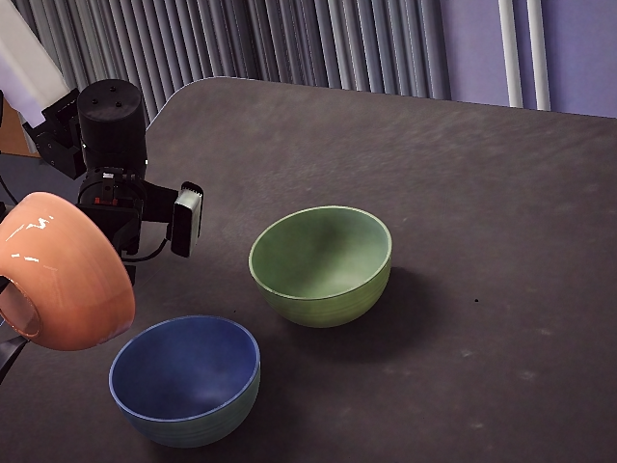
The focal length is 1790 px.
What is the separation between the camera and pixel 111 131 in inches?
66.56

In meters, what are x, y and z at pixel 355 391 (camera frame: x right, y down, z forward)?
(0.046, 0.157, 1.758)

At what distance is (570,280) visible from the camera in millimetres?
1835

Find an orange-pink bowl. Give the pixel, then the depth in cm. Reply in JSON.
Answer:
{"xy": [60, 296], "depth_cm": 150.4}

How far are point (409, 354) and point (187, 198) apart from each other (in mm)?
277

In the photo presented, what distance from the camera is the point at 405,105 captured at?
212.2 centimetres

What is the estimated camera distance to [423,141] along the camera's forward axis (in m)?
2.061

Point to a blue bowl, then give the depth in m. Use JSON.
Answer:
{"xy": [198, 405], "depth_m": 1.774}

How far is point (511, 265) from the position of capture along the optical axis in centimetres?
186.7

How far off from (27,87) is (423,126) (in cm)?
52.2

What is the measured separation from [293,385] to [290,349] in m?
0.053

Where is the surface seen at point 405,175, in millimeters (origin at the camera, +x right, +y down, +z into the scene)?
(109, -64, 2016)

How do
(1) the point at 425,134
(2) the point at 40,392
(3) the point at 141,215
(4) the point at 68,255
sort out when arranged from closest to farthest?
(4) the point at 68,255 → (3) the point at 141,215 → (2) the point at 40,392 → (1) the point at 425,134

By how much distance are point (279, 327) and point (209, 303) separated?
91 millimetres

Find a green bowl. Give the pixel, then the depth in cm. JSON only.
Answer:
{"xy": [337, 284], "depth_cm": 188.2}

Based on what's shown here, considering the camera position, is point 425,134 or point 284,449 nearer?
point 284,449

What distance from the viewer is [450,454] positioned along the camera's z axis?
5.484 feet

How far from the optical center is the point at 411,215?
1.958 metres

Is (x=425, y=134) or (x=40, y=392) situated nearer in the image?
(x=40, y=392)

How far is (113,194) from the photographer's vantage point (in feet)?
5.419
